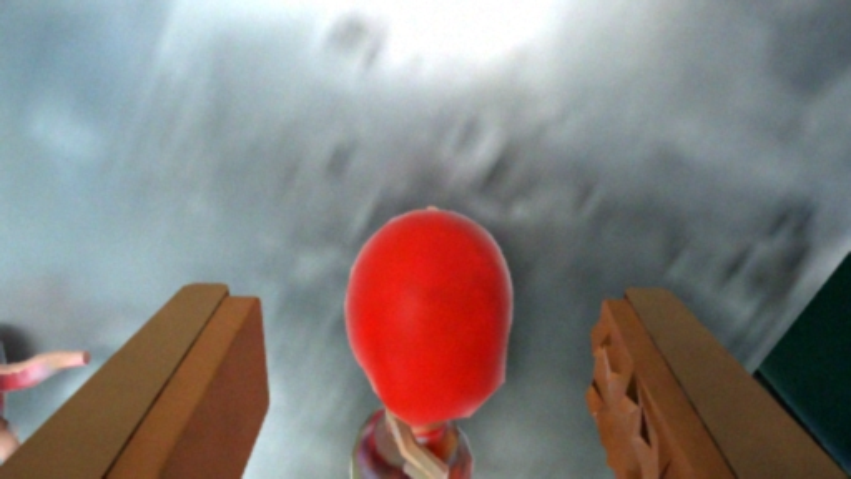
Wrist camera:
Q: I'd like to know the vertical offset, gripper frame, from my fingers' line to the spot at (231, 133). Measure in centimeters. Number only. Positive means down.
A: -1.7
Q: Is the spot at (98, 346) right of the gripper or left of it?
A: left
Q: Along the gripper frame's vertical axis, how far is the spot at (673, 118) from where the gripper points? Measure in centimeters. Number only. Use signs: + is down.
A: -1.9
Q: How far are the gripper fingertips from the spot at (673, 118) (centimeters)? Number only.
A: 3.7
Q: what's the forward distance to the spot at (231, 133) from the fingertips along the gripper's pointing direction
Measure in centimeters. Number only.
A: 1.7
